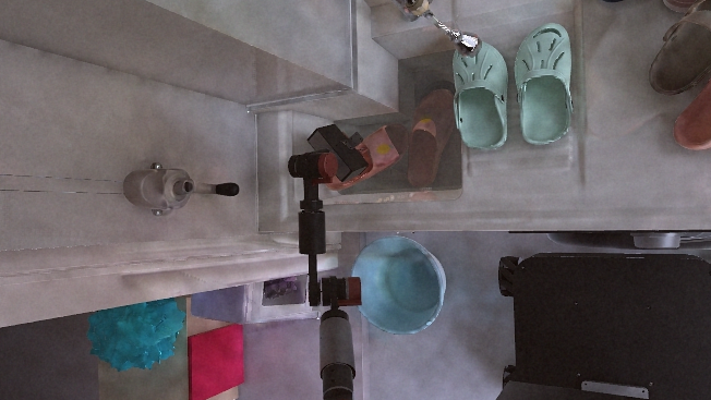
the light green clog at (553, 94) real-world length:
0.23 m.
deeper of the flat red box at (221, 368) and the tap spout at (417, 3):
The flat red box.
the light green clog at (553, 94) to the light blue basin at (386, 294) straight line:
1.35 m.
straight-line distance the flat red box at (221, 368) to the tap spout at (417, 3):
2.03 m.
